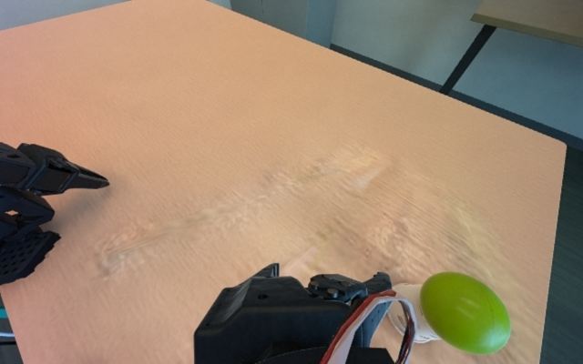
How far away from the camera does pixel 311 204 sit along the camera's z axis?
1.089 feet

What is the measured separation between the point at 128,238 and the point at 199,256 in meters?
0.11

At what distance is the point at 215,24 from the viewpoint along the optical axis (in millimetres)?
729

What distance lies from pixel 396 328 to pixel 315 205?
0.609ft

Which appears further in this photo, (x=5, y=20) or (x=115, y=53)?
(x=5, y=20)

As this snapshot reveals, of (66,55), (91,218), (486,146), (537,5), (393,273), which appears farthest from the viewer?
(537,5)

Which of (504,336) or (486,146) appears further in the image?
(486,146)

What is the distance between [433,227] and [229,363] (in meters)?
0.34

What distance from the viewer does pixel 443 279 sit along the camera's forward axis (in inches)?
7.11

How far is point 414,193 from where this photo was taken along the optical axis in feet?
1.14

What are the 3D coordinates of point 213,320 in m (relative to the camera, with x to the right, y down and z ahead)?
(-0.031, 0.056, 0.081)

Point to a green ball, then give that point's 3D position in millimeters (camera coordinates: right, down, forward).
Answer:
[459, 307], at (134, 100, 161)

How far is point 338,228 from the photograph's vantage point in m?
0.31

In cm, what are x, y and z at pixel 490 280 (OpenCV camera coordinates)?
(27.1, 13.4, 27.4)

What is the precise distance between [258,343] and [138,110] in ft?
1.80

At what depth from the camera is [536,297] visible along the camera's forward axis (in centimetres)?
26.4

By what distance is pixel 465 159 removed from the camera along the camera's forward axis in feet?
1.29

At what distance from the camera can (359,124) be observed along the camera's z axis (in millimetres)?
445
